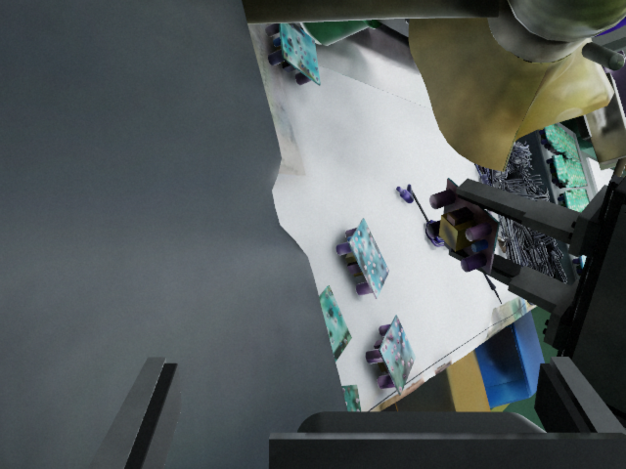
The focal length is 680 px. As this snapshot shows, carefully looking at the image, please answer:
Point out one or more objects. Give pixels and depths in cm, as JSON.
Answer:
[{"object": "circuit board", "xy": [568, 173], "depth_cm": 129.4}]

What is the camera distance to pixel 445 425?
0.061 metres

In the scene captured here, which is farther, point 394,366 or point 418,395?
point 418,395

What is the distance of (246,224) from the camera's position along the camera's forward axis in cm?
33.0

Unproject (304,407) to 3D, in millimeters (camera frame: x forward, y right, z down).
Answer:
(332, -4, 85)

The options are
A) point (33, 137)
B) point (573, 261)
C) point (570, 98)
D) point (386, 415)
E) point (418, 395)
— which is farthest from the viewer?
point (418, 395)

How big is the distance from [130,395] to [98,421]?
0.097 meters

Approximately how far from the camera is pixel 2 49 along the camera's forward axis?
0.231 meters

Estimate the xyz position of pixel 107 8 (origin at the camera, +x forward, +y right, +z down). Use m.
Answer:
(0.283, -0.086, -0.094)

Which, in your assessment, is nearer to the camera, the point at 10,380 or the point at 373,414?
the point at 373,414

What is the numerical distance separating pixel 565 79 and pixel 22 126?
36.8 cm

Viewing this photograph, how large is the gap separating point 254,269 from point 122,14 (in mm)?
128

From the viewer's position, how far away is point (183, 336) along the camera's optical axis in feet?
0.889

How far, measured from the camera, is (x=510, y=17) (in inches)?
16.29

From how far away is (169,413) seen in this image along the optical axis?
14.3cm

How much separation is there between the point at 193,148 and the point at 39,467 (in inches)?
6.08

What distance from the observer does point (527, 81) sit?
1.470 feet

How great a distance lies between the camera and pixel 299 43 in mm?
533
